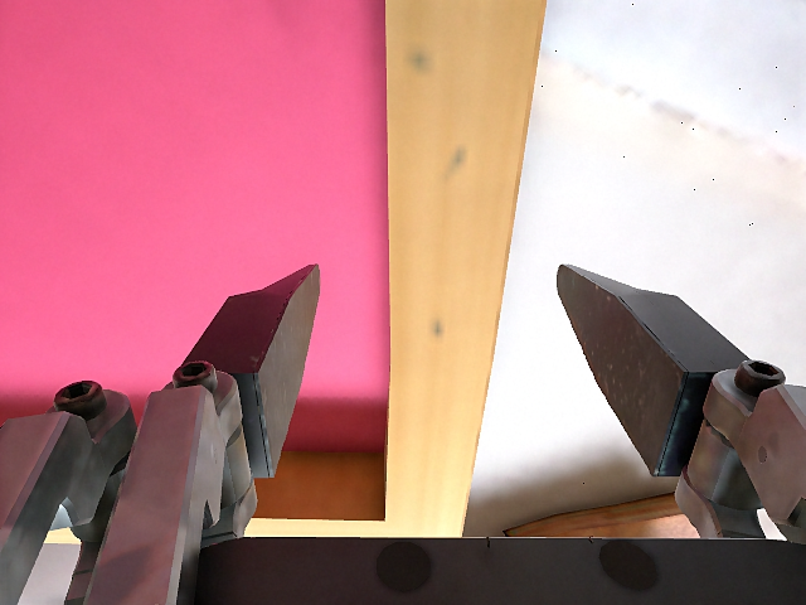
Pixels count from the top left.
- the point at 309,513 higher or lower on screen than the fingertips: Lower
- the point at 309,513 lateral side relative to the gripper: Left
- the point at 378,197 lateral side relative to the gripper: Left
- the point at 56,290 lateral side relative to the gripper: Left
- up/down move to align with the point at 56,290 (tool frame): Down 2.5 cm
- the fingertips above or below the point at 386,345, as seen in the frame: Above
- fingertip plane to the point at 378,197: 3.3 cm
